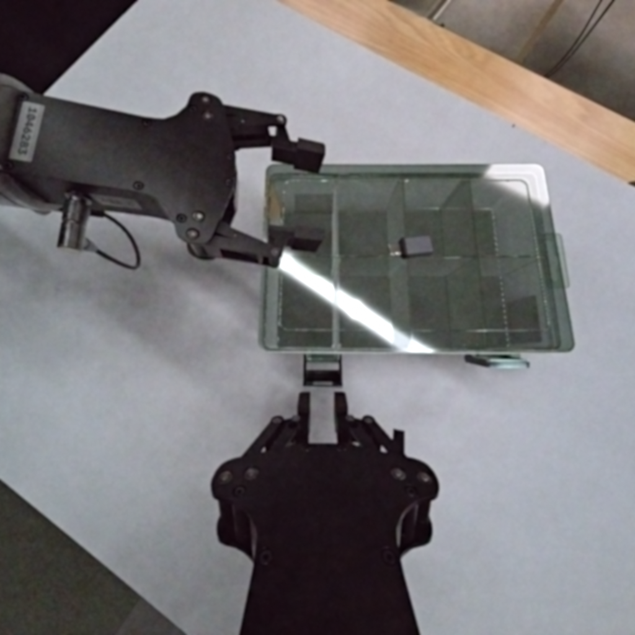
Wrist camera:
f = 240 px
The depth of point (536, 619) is 170 millimetres.
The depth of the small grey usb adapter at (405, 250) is 152 millimetres.
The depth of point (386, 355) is 199 millimetres.
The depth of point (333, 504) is 87 millimetres.
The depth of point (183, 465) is 187 millimetres.
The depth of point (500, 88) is 265 millimetres.
